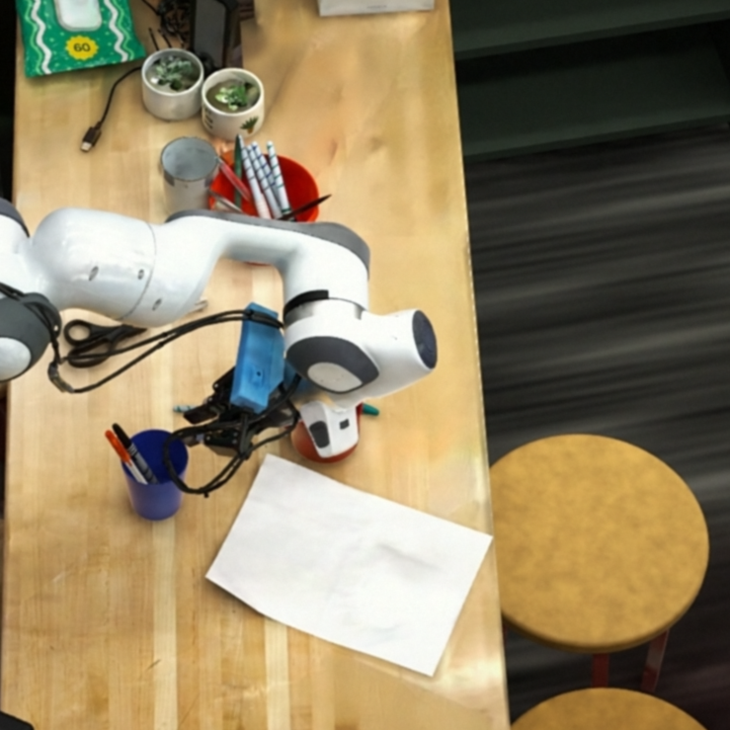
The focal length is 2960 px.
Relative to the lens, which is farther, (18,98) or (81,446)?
(18,98)

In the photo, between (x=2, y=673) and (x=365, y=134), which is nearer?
(x=2, y=673)

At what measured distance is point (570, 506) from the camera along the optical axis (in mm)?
3993

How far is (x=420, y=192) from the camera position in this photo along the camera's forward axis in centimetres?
388.0

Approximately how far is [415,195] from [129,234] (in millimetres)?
826

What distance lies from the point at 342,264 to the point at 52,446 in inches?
21.19

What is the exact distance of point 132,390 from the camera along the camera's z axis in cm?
368.7

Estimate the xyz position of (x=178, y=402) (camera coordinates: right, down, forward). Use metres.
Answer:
(-0.232, 0.047, 3.679)

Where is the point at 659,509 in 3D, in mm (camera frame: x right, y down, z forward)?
(397, 194, 3994)

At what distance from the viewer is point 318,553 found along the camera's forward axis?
3.557 m

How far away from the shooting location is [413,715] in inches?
135.34

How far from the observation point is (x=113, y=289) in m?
3.110

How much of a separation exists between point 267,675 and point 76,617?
0.238 m

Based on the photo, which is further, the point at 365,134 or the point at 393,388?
the point at 365,134

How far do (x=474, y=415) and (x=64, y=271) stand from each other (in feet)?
2.496

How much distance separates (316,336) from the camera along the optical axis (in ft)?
10.665

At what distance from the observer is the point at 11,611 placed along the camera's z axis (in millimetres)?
3501
